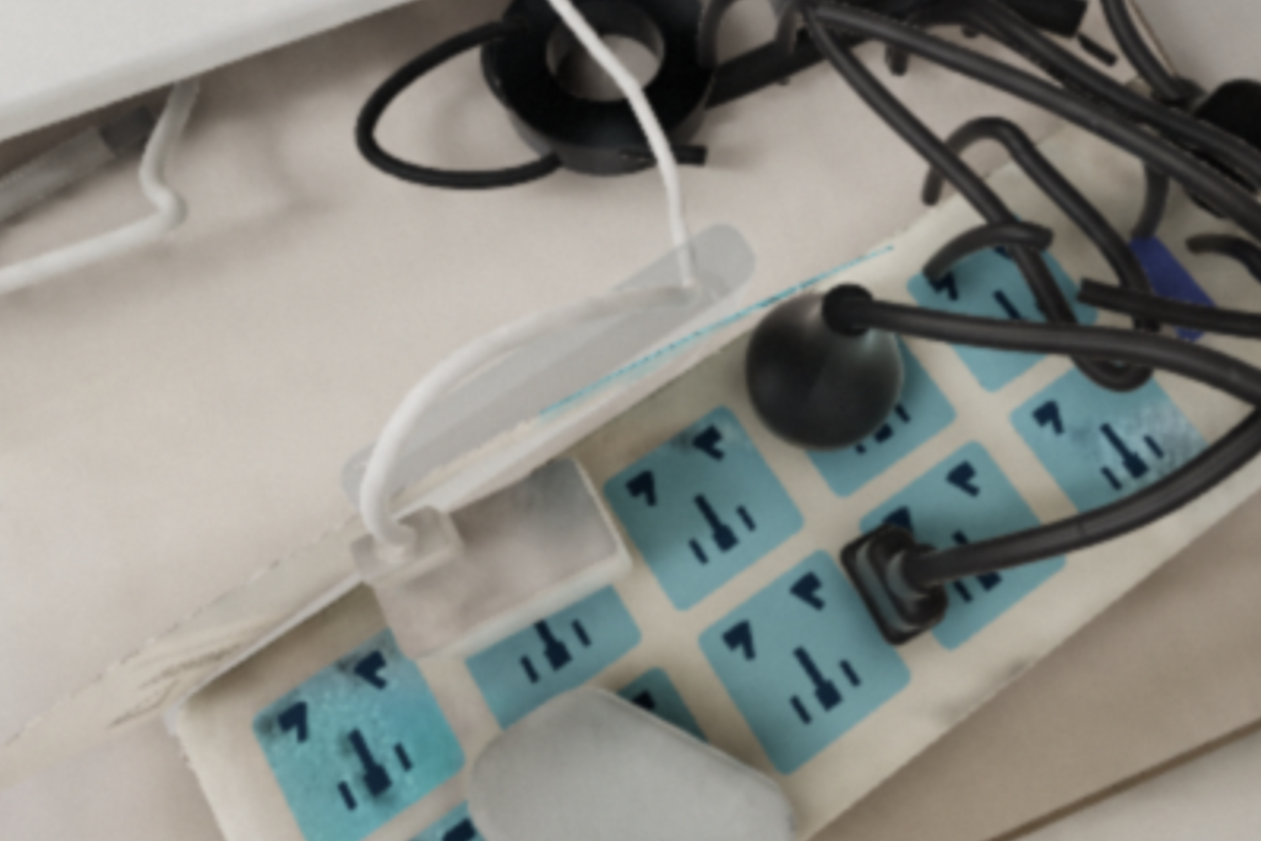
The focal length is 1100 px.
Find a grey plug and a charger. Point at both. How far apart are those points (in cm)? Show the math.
Grey plug: at (589, 773), depth ≈ 20.9 cm
Charger: at (488, 580), depth ≈ 20.4 cm
Difference in the image plane ≈ 4.2 cm
Depth difference = 20.9 − 20.4 = 0.5 cm
Total distance = √(difference in the image plane² + depth difference²) = √(4.2² + 0.5²) = 4.2 cm
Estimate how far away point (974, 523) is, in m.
0.249
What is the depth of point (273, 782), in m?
0.230
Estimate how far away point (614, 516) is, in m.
0.250
